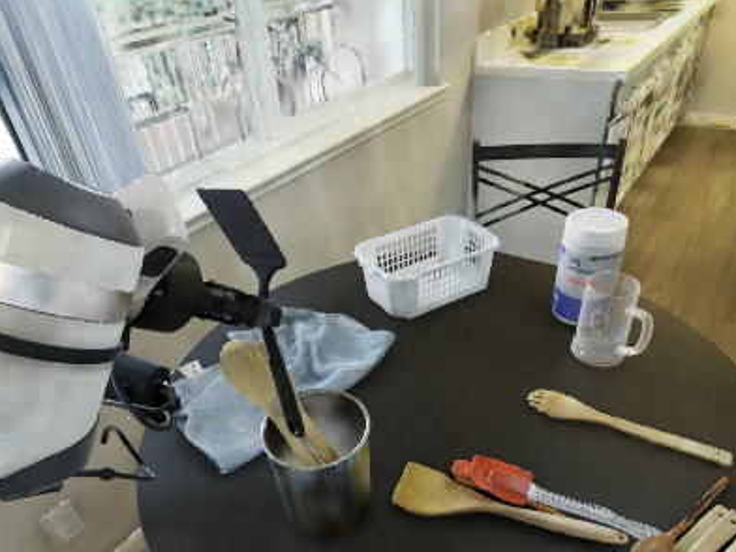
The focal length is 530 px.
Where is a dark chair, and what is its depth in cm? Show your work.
Location: (614, 153)
Opposite edges: (471, 183), (619, 181)
Apparent size = √((619 - 471)² + (183 - 181)²) = 148 px
Actual size ≈ 43.3 cm
Depth = focal length × actual size / apparent size = 530 × 43.3 / 148 = 155.1 cm
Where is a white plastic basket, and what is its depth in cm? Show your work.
Location: (395, 286)
Opposite edges: (366, 287), (499, 242)
Apparent size = √((499 - 366)² + (287 - 242)²) = 140 px
Actual size ≈ 30.3 cm
Depth = focal length × actual size / apparent size = 530 × 30.3 / 140 = 114.7 cm
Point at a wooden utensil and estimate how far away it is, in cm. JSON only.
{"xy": [545, 406], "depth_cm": 89.7}
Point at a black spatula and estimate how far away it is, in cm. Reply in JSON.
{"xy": [265, 260], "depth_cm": 55.1}
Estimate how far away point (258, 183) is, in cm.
151.4
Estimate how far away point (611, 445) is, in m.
0.828
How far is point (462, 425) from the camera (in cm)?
88.9
